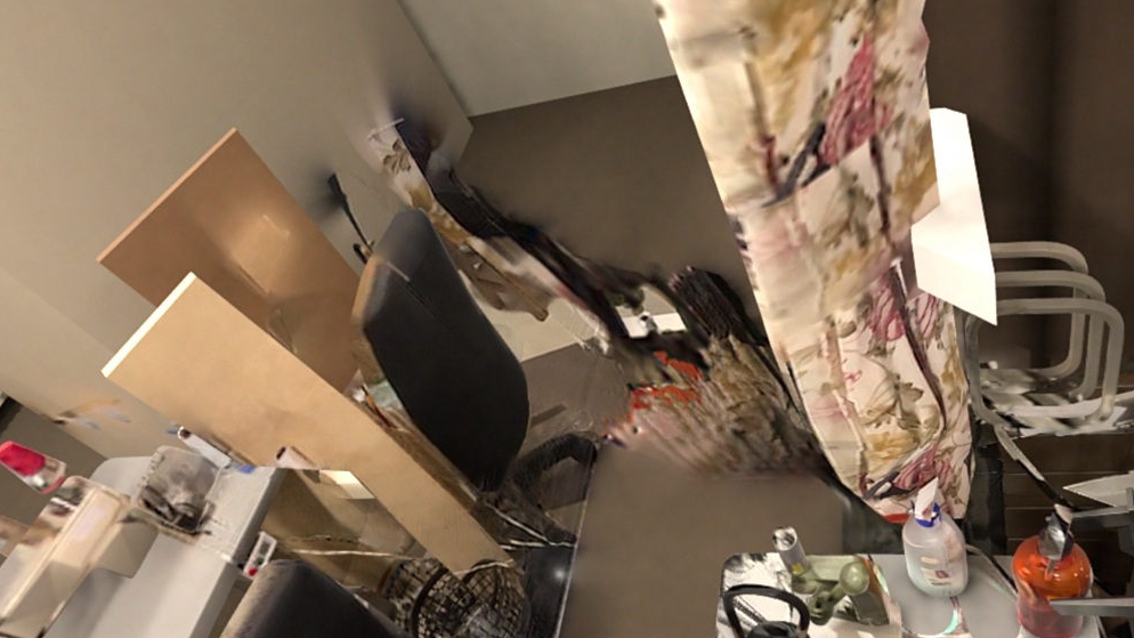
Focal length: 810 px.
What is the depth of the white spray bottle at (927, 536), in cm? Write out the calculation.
Physical span: about 7.0 cm
Edges: (903, 541), (960, 531)
Apparent span = sqrt((960 - 903)^2 + (541 - 531)^2) = 58 px
Distance = focal length * physical span / apparent span = 810 * 7.0 / 58 = 97.8 cm
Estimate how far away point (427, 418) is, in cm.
155.4
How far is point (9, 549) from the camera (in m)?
1.594
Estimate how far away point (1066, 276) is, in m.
0.847
